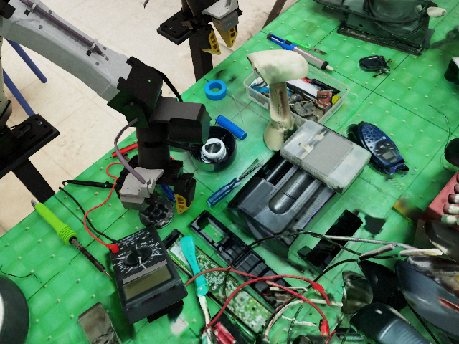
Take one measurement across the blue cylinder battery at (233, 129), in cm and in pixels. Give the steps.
Real size ≈ 7.8 cm
Endpoints: (217, 117), (245, 138)
Size in the image = √((245 − 217)² + (138 − 117)²) = 35 px
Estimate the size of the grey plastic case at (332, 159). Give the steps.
Real size ≈ 14.0 cm
Endpoints: (293, 133), (357, 175)
Size in the image = √((357 − 293)² + (175 − 133)²) = 77 px
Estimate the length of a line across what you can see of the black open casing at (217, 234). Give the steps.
Real size ≈ 4.8 cm
Endpoints: (208, 245), (226, 226)
Size in the image = √((226 − 208)² + (245 − 226)²) = 26 px
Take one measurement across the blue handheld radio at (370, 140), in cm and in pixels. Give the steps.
Real size ≈ 12.4 cm
Endpoints: (357, 124), (396, 170)
Size in the image = √((396 − 357)² + (170 − 124)²) = 60 px
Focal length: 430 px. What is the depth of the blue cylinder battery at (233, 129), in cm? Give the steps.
Depth = focal length × real size / size in the image = 430 × 7.8 / 35 = 95.8 cm
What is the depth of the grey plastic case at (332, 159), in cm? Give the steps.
Depth = focal length × real size / size in the image = 430 × 14.0 / 77 = 78.2 cm
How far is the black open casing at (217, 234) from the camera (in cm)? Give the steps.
Depth = focal length × real size / size in the image = 430 × 4.8 / 26 = 79.4 cm
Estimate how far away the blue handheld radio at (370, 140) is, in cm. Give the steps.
Depth = focal length × real size / size in the image = 430 × 12.4 / 60 = 88.9 cm
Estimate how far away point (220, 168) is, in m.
0.862
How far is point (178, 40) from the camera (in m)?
1.091
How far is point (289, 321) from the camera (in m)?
0.696
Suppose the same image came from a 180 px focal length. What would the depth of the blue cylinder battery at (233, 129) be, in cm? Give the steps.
Depth = focal length × real size / size in the image = 180 × 7.8 / 35 = 40.1 cm
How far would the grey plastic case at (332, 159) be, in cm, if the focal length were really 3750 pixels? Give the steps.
Depth = focal length × real size / size in the image = 3750 × 14.0 / 77 = 681.8 cm
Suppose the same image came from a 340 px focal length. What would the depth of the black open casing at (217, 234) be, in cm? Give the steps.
Depth = focal length × real size / size in the image = 340 × 4.8 / 26 = 62.8 cm
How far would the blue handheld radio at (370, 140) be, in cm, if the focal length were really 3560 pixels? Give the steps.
Depth = focal length × real size / size in the image = 3560 × 12.4 / 60 = 735.7 cm
